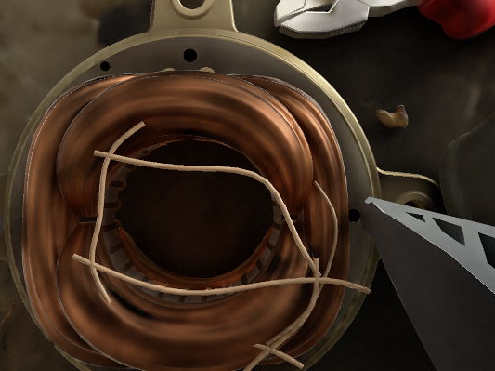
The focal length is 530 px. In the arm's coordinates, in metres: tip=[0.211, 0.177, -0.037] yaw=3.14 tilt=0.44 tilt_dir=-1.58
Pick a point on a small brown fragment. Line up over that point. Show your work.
Small brown fragment: at (398, 119)
Where the gripper would land: (191, 211)
Offset right in the picture ~ 0.068 m
Offset up in the picture ~ 0.030 m
Picture right, in the arm's axes = (cos(yaw), sin(yaw)) = (cos(3.14), sin(3.14)) = (-1.000, 0.002)
Picture up, in the arm's axes = (-sin(yaw), cos(yaw)) = (-0.002, -1.000)
Move = offset right * picture right + offset up * picture up = 0.068 * (-1.000, 0.002) + 0.030 * (-0.002, -1.000) = (-0.068, -0.030) m
New position = tip + move = (0.211, 0.177) + (-0.068, -0.030) = (0.143, 0.147) m
Length of the move = sqrt((-0.068)**2 + (-0.030)**2) = 0.074 m
Already lined up (within 0.02 m)? 0.074 >= 0.02, so no
